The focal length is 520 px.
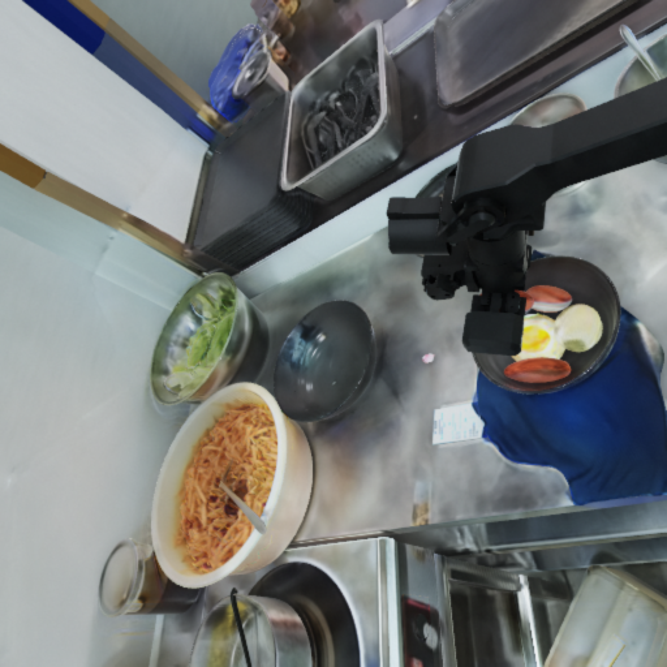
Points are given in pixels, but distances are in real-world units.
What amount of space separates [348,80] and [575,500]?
0.96 m

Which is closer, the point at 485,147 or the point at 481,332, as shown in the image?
the point at 485,147

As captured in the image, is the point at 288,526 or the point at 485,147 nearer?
the point at 485,147

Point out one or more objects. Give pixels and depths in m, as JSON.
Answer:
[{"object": "lidded jar", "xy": [164, 597], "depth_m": 0.957}, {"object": "wide empty black bowl", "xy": [304, 371], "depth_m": 1.030}]

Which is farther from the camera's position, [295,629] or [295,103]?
[295,103]

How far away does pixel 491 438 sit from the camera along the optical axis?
2.424 ft

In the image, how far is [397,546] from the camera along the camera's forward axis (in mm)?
807

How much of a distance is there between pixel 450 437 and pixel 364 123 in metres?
0.64

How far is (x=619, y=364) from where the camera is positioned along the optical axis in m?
0.66

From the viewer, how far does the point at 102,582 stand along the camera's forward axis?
97.8 centimetres

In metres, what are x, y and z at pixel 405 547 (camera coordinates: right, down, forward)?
(0.113, 0.336, 0.822)

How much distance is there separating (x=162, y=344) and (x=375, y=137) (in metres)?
0.69

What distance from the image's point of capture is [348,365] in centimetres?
98.5

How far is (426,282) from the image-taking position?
0.58 metres

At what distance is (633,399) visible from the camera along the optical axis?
637mm

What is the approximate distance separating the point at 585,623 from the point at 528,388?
60.6cm

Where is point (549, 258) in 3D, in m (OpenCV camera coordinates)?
(0.295, -0.103, 0.718)

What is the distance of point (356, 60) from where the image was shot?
3.709 feet
